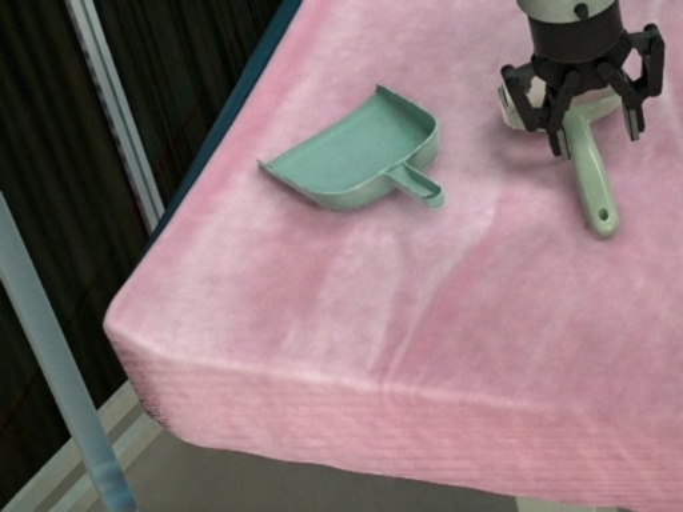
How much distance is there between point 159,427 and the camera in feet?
9.26

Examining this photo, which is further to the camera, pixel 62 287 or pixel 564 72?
pixel 62 287

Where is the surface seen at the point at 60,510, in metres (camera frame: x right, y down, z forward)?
(-0.336, 0.304, 2.735)

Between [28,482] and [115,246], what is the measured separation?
29.5 cm

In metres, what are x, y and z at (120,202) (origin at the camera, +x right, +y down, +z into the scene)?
(-0.255, -0.062, 2.643)

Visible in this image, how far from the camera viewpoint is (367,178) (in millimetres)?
2075

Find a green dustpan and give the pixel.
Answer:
(359,154)

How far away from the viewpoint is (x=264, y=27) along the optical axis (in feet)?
9.50

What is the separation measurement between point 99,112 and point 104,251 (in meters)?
0.18

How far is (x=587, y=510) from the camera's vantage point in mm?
2089

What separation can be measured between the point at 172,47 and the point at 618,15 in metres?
0.95

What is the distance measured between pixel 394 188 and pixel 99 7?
62.5 centimetres

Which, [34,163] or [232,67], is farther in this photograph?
[232,67]

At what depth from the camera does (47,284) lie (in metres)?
2.60

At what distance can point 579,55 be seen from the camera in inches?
72.80

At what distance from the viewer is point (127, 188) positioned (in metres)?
2.65

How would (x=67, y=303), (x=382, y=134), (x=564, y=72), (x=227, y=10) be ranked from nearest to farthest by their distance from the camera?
(x=564, y=72) → (x=382, y=134) → (x=67, y=303) → (x=227, y=10)

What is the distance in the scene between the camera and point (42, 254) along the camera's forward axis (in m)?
2.57
